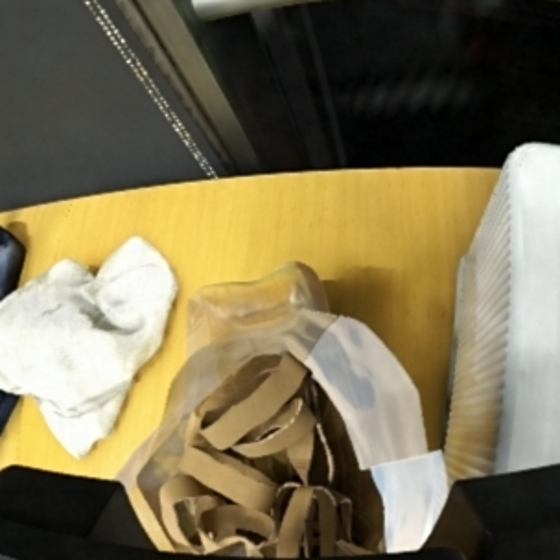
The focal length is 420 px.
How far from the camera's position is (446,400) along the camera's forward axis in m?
0.298

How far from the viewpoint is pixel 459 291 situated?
325 mm

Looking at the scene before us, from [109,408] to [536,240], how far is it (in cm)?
36.8

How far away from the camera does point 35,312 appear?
0.369 m

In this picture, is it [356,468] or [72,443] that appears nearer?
[356,468]

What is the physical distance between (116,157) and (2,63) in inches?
7.70

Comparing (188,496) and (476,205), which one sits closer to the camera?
(188,496)

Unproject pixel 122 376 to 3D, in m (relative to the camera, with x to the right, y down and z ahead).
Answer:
(-0.148, 0.089, 0.366)

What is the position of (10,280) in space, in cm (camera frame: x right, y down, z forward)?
(-34.6, -0.2, 46.2)

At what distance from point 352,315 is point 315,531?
0.661 ft

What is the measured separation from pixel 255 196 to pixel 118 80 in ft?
0.609

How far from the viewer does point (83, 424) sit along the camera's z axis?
0.356 metres

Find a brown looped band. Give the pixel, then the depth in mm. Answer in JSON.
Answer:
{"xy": [299, 498], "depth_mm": 156}

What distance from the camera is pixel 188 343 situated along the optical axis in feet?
0.648

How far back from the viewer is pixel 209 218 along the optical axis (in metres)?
0.425

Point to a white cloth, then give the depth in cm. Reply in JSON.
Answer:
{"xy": [58, 326], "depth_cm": 36.3}

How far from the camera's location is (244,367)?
179mm

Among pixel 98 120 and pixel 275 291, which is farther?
pixel 98 120

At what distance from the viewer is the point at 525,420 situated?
0.147 metres
